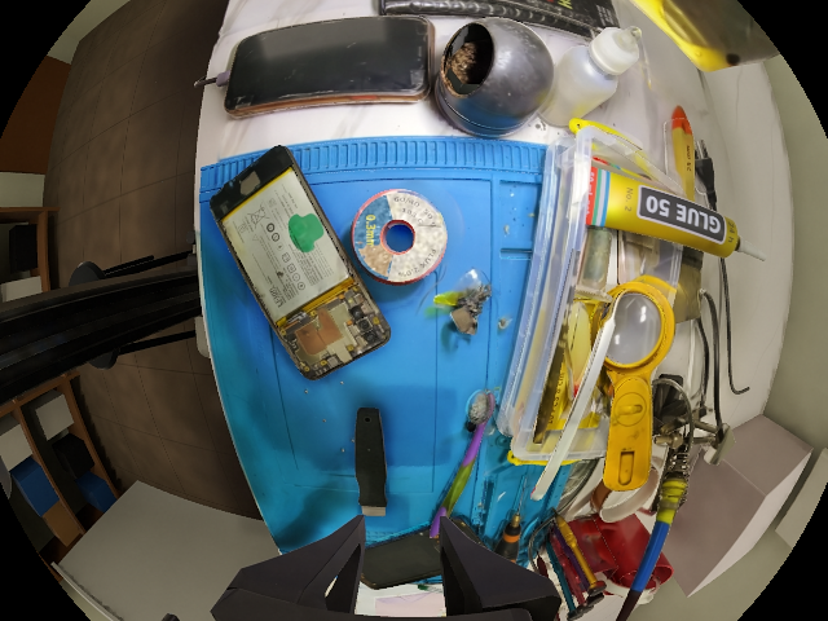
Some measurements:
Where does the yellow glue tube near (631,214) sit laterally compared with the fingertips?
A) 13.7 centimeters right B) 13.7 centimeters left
A
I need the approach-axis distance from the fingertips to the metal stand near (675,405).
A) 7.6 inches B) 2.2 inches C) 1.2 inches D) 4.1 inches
D
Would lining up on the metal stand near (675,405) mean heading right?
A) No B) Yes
B
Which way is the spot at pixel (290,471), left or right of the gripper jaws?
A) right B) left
B
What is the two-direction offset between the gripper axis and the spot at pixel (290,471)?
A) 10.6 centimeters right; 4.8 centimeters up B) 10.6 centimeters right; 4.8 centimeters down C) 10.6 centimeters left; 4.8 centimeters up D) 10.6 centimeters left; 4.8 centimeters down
D
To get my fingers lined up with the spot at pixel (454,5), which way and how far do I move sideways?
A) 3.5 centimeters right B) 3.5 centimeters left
A
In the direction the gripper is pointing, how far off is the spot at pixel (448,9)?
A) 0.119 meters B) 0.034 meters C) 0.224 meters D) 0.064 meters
B
